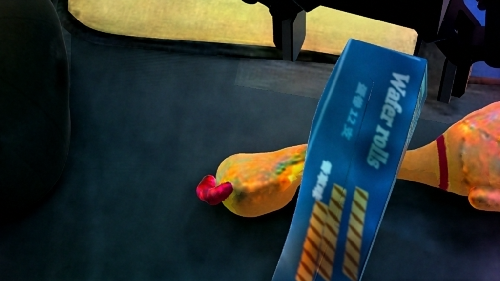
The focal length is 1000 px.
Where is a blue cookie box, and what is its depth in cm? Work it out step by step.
Location: (372, 115)
Edge pixels: (305, 154), (393, 186)
Size in pixels = √((393 − 305)² + (186 − 154)²) = 94 px
Real size ≈ 5.6 cm
Depth = focal length × real size ÷ size in pixels = 1000 × 5.6 ÷ 94 = 59.6 cm
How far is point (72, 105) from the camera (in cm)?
73.2
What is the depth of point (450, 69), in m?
0.532
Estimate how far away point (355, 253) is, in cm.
58.0
